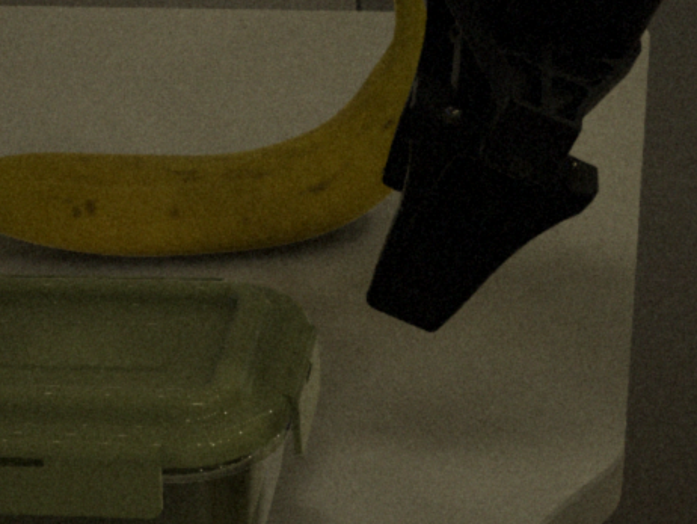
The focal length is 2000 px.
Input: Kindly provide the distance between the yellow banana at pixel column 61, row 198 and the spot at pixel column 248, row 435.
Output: around 0.230 meters
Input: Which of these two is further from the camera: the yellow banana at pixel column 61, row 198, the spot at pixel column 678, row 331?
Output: the spot at pixel column 678, row 331
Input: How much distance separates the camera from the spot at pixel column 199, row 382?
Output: around 0.560 meters
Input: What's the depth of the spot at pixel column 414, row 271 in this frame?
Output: around 0.568 meters
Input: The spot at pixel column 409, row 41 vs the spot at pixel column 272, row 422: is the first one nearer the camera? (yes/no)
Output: no
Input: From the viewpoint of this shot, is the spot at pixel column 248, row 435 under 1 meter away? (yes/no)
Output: yes
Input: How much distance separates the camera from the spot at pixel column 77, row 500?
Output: around 0.544 meters
